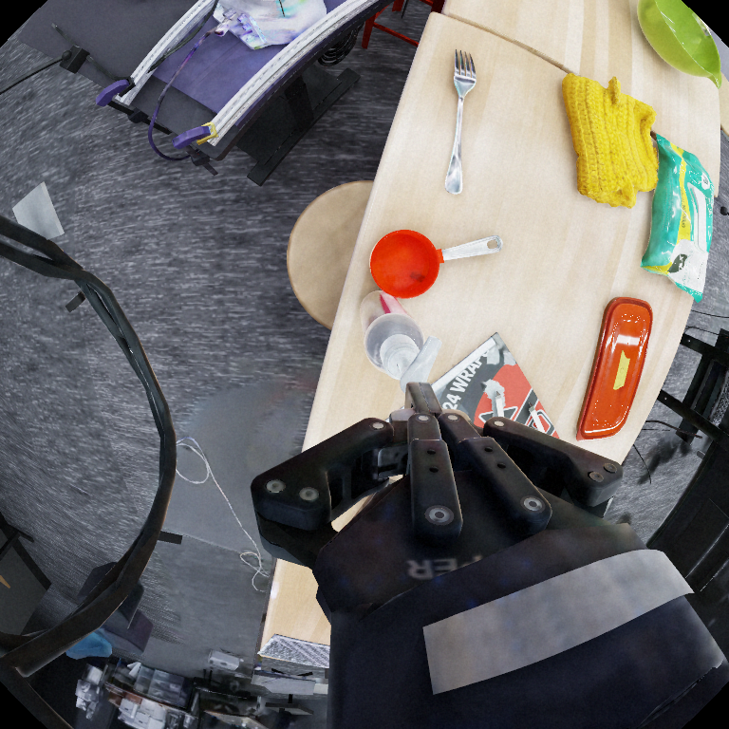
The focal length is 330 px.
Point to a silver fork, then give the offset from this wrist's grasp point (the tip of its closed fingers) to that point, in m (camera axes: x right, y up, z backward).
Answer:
(453, 177), offset (0.074, 0.232, -0.155)

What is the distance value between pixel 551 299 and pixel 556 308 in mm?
16

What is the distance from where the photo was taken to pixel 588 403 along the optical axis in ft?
1.420

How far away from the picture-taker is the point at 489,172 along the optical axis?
32.9 cm

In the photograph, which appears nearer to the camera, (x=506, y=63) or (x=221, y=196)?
(x=506, y=63)

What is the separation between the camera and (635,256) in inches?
14.28

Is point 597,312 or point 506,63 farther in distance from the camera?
point 597,312

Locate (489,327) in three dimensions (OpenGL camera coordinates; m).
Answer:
(0.156, 0.046, -0.395)

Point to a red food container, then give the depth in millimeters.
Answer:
(630, 313), 379 millimeters

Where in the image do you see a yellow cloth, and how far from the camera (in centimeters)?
[619, 169], 27.9 centimeters

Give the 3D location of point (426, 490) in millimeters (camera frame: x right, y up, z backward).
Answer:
(16, -32, -80)

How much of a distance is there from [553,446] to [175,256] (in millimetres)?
1542

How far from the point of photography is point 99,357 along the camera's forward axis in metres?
1.396

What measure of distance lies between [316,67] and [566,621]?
4.844 ft

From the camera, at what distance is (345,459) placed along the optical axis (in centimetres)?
10.4

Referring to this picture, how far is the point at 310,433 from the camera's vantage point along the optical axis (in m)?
0.437

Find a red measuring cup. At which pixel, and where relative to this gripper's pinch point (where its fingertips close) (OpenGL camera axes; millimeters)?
(401, 251), offset (15, 146, -184)

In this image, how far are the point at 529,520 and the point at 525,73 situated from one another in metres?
0.493

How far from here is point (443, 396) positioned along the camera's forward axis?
420 millimetres

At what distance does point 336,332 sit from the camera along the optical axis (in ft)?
1.283

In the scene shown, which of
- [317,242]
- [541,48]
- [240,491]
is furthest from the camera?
[240,491]

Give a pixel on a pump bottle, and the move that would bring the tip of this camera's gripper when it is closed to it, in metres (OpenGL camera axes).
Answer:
[404,357], offset (-0.001, 0.023, -0.041)
